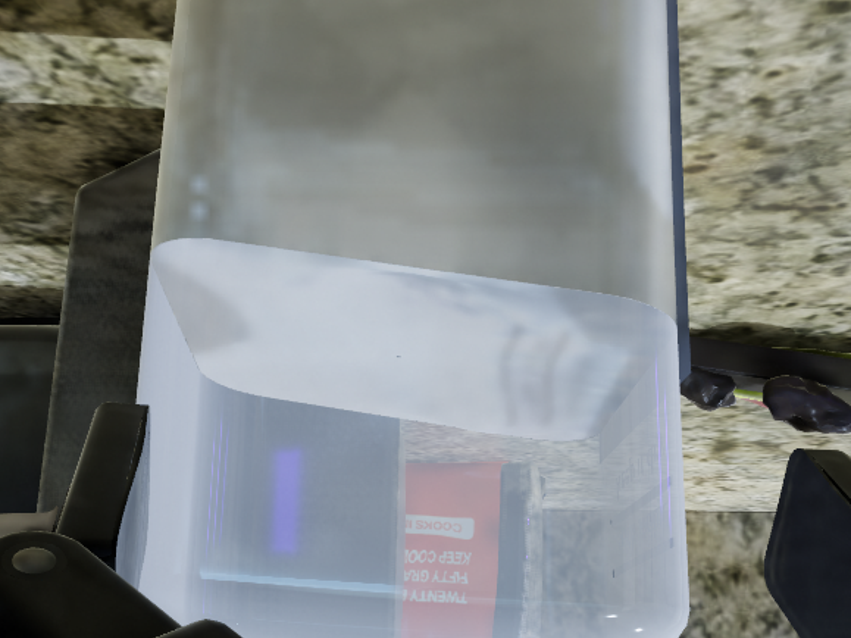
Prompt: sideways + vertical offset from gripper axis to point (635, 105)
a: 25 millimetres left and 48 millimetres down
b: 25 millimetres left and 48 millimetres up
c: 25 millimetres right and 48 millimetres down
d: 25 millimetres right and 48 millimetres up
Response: d

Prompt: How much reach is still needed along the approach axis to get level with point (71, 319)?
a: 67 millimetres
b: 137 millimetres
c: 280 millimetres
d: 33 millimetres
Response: b

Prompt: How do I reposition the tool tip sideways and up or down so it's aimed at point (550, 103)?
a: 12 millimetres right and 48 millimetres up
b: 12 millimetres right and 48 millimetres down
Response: a

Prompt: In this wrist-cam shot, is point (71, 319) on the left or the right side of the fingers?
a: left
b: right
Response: a

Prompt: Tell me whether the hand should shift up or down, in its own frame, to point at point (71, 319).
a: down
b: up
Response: a

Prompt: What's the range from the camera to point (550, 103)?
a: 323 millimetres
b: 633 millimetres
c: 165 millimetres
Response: c

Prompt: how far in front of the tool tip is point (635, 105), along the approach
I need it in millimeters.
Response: 11 millimetres.

